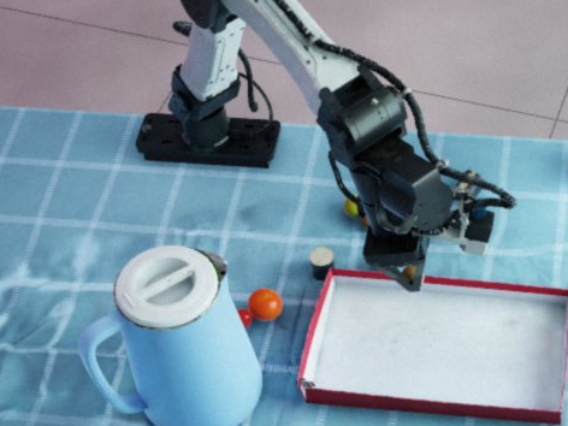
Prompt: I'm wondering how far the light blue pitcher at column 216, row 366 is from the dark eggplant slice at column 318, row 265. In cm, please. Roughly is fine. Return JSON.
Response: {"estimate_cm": 26}

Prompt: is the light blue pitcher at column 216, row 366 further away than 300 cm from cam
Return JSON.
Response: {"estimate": false}

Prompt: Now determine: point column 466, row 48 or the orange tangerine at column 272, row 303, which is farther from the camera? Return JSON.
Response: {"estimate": "point column 466, row 48"}

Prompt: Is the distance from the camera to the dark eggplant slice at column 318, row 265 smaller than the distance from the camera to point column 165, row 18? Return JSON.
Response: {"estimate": true}

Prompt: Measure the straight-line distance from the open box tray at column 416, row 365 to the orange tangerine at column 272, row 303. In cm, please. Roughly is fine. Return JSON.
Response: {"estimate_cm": 20}

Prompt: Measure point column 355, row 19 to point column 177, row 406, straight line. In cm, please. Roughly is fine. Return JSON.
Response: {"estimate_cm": 157}

